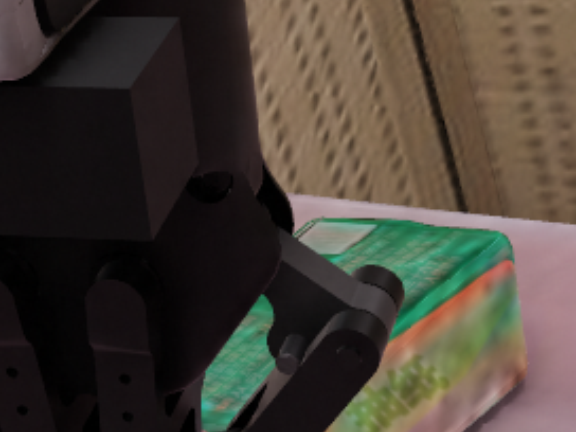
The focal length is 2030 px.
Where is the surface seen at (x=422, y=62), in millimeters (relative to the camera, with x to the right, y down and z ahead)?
(85, -97, 1282)

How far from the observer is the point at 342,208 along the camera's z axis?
0.880 meters

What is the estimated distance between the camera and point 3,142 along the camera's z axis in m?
0.299

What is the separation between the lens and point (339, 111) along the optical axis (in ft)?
4.331

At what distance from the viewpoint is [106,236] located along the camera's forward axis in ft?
0.994

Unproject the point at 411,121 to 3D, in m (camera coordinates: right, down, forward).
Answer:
(0.080, -0.060, 1.304)

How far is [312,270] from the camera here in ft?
1.274

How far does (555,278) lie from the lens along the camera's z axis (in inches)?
30.23

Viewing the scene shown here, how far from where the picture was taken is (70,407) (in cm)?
41.0

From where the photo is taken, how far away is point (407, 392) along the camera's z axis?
2.150 feet

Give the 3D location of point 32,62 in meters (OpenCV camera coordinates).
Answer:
(-0.036, -0.022, 0.289)

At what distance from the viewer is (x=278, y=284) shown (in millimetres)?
388

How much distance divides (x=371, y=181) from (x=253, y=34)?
124 millimetres
